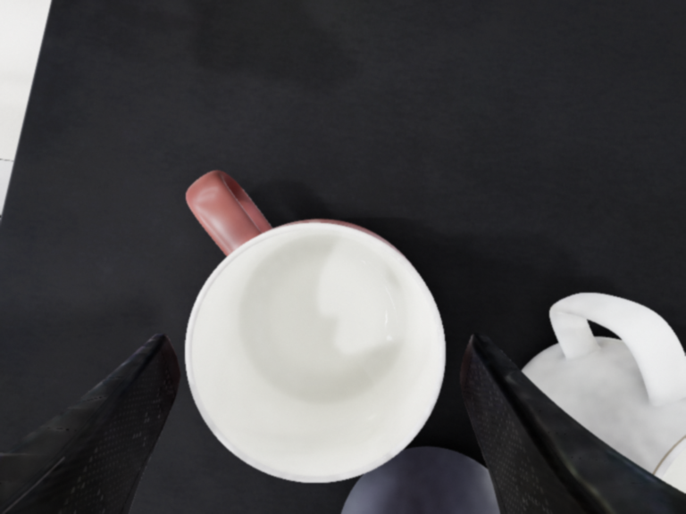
In this image, is the red cup seen at x=330, y=310 over 50 cm away from the camera? Yes or no?
no

In terms of depth, which comes first from the camera: point x=116, y=135 or point x=509, y=374?
point x=509, y=374

quick q: point x=642, y=239 farther from cam than point x=647, y=461? Yes or no?
yes

What is the Euclidean distance between the red cup seen at x=330, y=310 and point x=617, y=164, in centimeters?
17.2

How far does the camera sit from point x=662, y=240, in centimeters?
20.8

